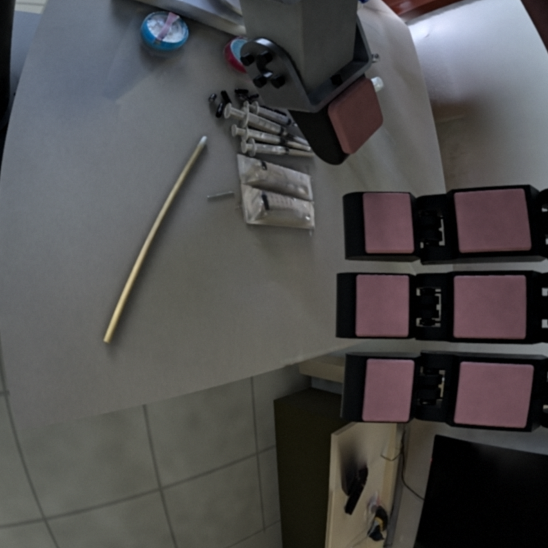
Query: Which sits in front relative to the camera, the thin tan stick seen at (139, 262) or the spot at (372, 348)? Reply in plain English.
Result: Of the spot at (372, 348) and the thin tan stick seen at (139, 262), the one nearer the lens is the thin tan stick seen at (139, 262).
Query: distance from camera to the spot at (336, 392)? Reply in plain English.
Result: The camera sees the spot at (336, 392) at a depth of 54.0 in.
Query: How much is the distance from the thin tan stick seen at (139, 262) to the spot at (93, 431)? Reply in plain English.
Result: distance from the thin tan stick seen at (139, 262) to the spot at (93, 431) is roughly 35.1 in
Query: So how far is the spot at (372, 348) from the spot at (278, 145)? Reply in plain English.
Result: Going straight from the spot at (372, 348) to the spot at (278, 145) covers 40.5 in.
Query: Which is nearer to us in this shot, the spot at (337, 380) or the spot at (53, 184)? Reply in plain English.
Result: Of the spot at (337, 380) and the spot at (53, 184), the lower depth value goes to the spot at (53, 184).
